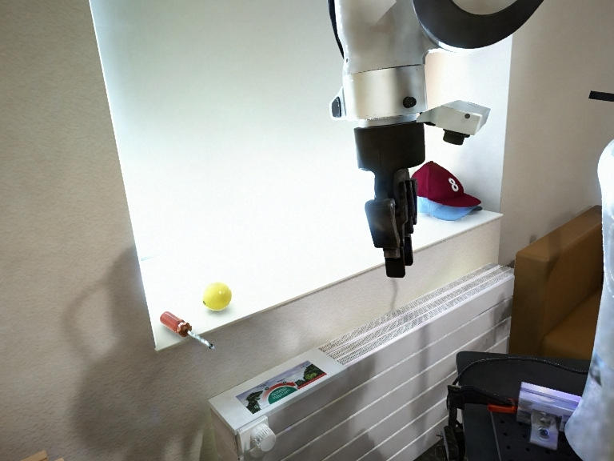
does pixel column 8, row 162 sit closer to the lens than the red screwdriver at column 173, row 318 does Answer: yes
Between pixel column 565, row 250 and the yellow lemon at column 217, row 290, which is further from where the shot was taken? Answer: pixel column 565, row 250
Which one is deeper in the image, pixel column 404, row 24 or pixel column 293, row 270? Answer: pixel column 293, row 270
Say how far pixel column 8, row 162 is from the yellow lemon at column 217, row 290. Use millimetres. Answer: roughly 466 millimetres
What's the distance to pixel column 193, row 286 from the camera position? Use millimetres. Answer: roughly 1168 millimetres
